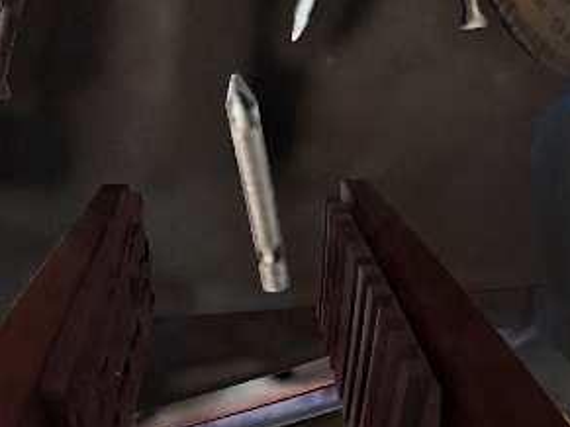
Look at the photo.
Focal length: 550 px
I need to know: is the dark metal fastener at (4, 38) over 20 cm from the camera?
No.
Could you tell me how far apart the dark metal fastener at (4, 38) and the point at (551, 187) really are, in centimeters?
12 cm.
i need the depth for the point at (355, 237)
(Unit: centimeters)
6 cm.
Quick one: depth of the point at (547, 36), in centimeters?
11 cm.
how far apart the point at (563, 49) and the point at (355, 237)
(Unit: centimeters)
9 cm.
